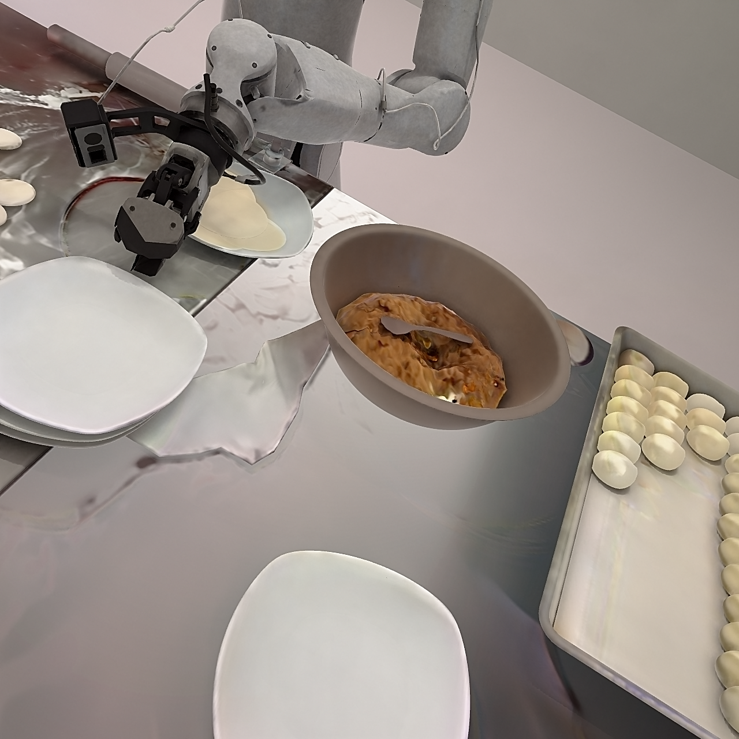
The scene depth at the white square plate seen at (288, 201) is 0.851 m.
The estimated depth of the large bowl seen at (543, 361) from the camera is 0.720 m.
In this image, the depth of the spot at (680, 423) is roughly 0.801 m.
Between the spot at (106, 276) and the dumpling seen at (713, 441), the lens is nearest to the spot at (106, 276).
The image puts the spot at (321, 720) at a depth of 0.454 m.
